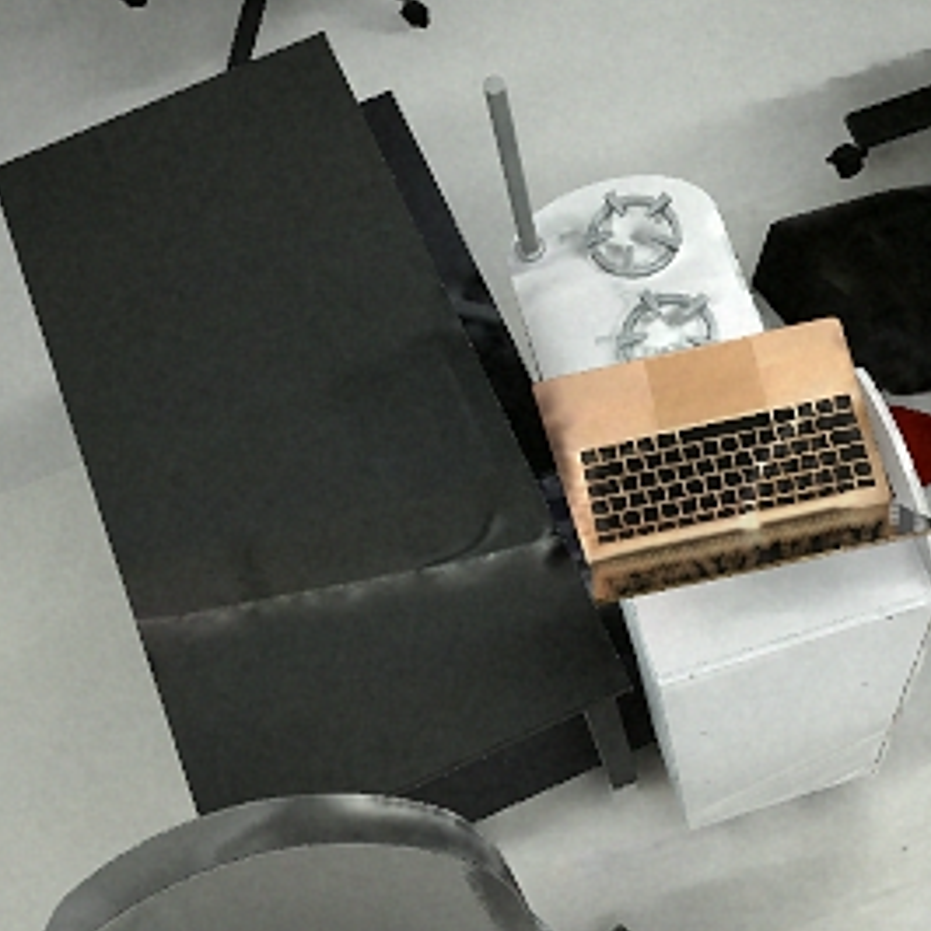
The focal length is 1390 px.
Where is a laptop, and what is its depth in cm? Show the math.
Pixel: (684, 442)
Opposite edges: (567, 494), (870, 427)
Size in pixels = √((870 - 567)² + (494 - 427)²) = 310 px
Real size ≈ 30.8 cm
Depth = focal length × real size / size in pixels = 1390 × 30.8 / 310 = 138.1 cm
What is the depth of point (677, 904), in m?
2.06
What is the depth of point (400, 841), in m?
1.25
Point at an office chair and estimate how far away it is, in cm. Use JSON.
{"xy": [194, 925], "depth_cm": 130.0}
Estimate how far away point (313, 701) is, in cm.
164.4
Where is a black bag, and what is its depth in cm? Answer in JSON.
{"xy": [869, 260], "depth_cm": 234.5}
